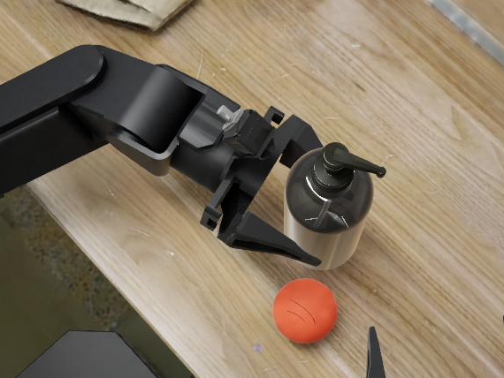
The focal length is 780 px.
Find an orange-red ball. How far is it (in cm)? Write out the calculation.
Location: (305, 306)
Edge pixels: (281, 287), (327, 333)
Size in pixels = sqrt((327 - 281)^2 + (333 - 287)^2) = 65 px
Physical size: about 6.0 cm
Distance from the camera = focal length * physical size / size in pixels = 780 * 6.0 / 65 = 72.0 cm
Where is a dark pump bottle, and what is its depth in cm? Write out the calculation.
Location: (330, 233)
Edge pixels: (283, 189), (365, 221)
Size in pixels = sqrt((365 - 283)^2 + (221 - 189)^2) = 88 px
Physical size: about 6.5 cm
Distance from the camera = focal length * physical size / size in pixels = 780 * 6.5 / 88 = 57.6 cm
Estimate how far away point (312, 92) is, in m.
0.832
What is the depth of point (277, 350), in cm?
76.5
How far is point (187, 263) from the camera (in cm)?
78.8
